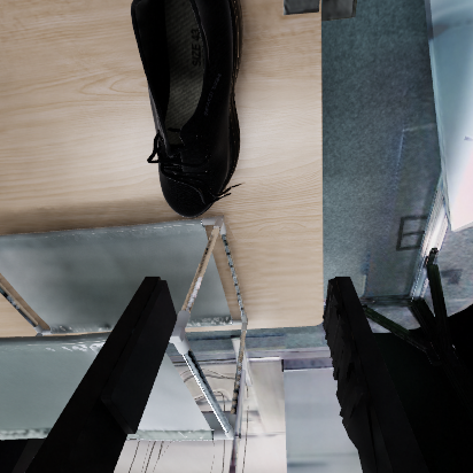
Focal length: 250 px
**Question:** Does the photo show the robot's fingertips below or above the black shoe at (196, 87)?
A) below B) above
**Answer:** A) below

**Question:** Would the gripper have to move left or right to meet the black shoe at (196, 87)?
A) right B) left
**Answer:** B) left

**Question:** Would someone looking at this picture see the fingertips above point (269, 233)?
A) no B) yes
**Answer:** A) no

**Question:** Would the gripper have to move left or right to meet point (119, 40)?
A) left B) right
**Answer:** A) left

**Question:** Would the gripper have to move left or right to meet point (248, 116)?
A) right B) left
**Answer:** B) left

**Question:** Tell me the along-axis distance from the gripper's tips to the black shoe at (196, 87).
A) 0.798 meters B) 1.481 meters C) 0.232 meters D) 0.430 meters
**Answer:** C) 0.232 meters

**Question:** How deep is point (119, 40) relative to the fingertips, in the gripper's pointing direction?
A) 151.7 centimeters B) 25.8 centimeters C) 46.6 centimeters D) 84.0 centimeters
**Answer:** B) 25.8 centimeters

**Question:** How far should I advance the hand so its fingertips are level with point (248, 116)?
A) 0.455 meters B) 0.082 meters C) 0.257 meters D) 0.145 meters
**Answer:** C) 0.257 meters

